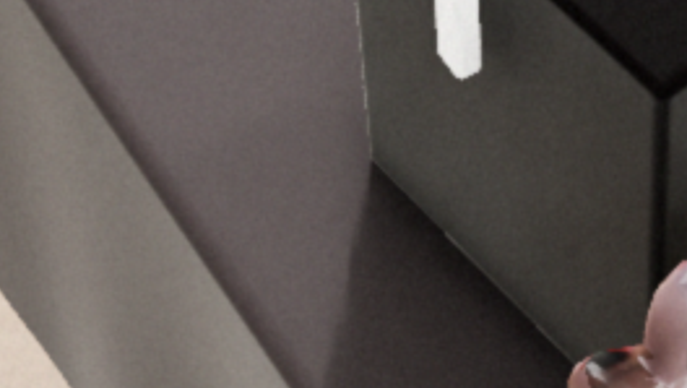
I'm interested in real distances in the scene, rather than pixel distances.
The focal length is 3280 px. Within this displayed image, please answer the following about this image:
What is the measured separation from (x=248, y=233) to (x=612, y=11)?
0.169 metres

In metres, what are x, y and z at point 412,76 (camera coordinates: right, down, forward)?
(0.016, -0.028, 0.776)

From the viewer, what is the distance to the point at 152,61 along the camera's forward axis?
2.811 feet

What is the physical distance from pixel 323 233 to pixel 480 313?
0.152 feet

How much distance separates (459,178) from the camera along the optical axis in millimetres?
788

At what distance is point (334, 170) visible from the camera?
2.732 ft

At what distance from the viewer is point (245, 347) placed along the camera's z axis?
2.704 ft

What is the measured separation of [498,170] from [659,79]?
9.9 centimetres

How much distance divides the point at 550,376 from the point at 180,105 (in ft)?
0.414

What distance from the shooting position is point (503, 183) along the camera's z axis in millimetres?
766

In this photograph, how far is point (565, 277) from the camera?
2.512 feet

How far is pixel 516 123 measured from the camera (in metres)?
0.739

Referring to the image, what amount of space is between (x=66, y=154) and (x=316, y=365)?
141 millimetres

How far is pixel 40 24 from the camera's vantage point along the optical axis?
873 millimetres

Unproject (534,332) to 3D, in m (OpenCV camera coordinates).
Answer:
(0.047, 0.034, 0.801)

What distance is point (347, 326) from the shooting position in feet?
2.641

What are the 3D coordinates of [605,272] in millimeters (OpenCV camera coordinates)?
(59, 18, 744)

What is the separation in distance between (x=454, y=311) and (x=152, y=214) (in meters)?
0.092
